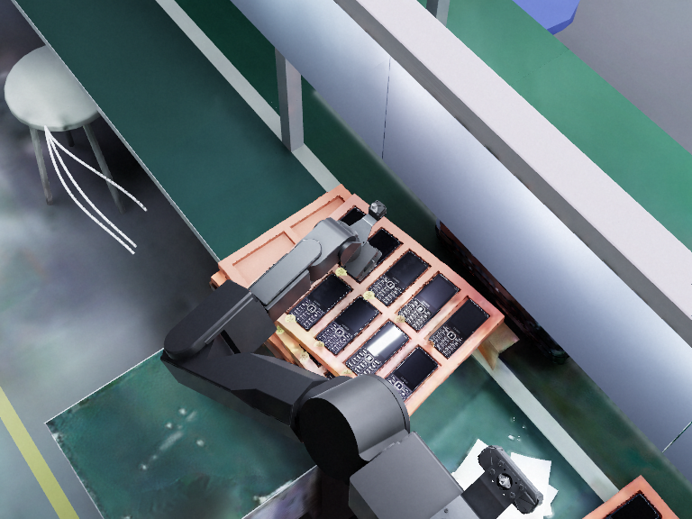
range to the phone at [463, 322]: 5.9 feet
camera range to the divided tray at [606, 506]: 5.6 feet
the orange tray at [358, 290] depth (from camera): 6.0 feet
